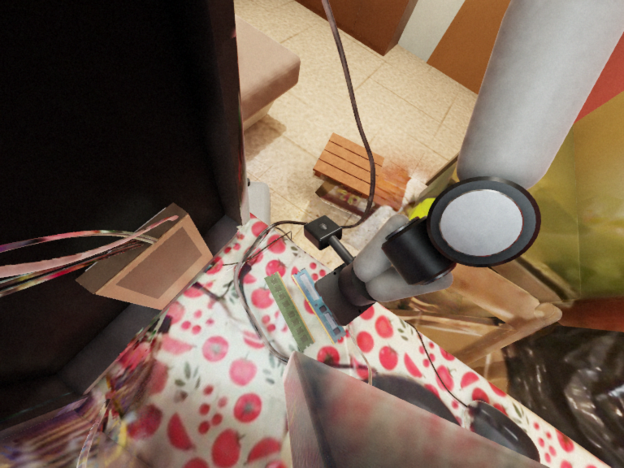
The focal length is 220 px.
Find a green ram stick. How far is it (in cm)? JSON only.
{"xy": [292, 310], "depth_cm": 36.5}
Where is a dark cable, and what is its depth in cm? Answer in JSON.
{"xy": [372, 172], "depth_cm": 40.7}
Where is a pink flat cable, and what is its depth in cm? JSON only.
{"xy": [6, 270], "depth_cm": 8.4}
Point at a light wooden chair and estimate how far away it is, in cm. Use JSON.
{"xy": [506, 307], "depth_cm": 51.1}
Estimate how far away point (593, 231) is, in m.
0.678
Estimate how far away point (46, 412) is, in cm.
21.8
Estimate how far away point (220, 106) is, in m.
0.187
